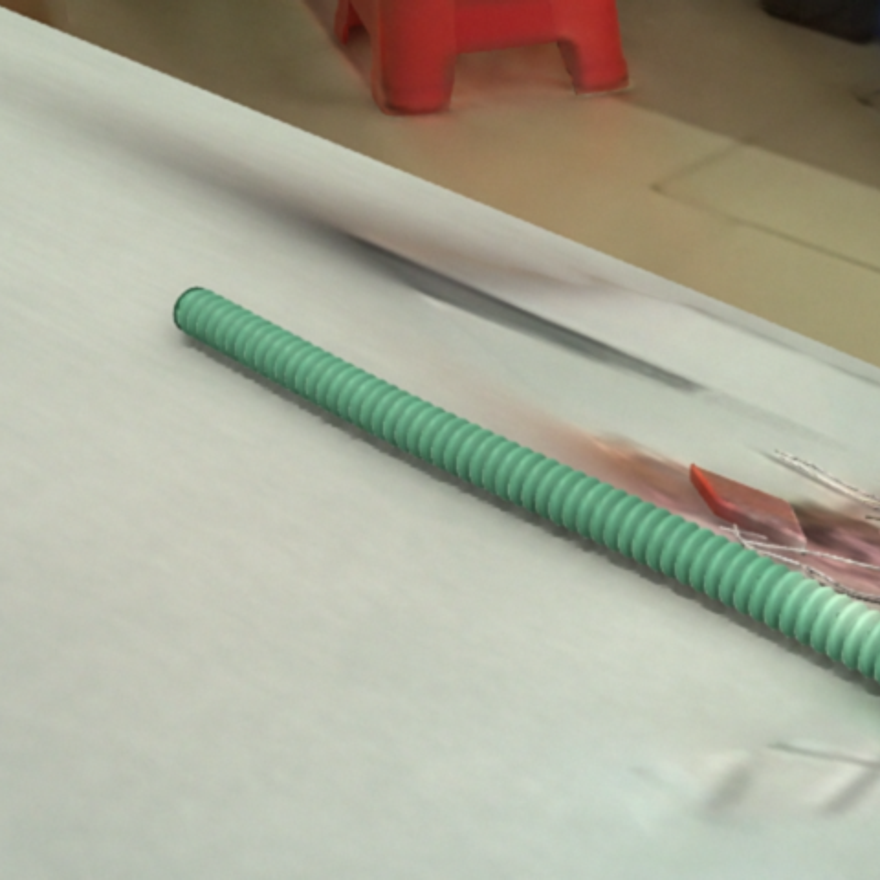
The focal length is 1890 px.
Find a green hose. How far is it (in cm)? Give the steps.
Pixel: (327, 378)
Endpoints: (570, 529), (595, 478)
Apparent size = sqrt((595 - 570)^2 + (529 - 478)^2) = 57 px
Physical size ≈ 2.3 cm
Distance from the camera = focal length * physical size / apparent size = 1890 * 2.3 / 57 = 76.3 cm
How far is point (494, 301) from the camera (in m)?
0.914
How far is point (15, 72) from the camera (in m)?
1.151
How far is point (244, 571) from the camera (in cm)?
72.1
